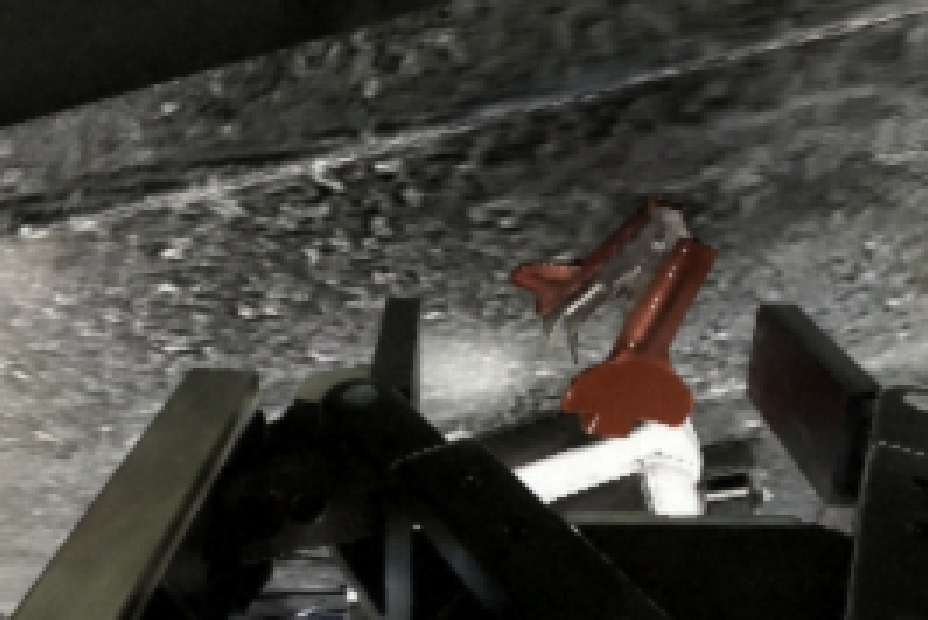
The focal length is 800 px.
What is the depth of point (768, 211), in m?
0.205
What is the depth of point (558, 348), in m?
0.266
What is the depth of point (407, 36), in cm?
17.8
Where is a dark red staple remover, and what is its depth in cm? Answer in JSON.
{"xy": [656, 274], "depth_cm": 18.5}
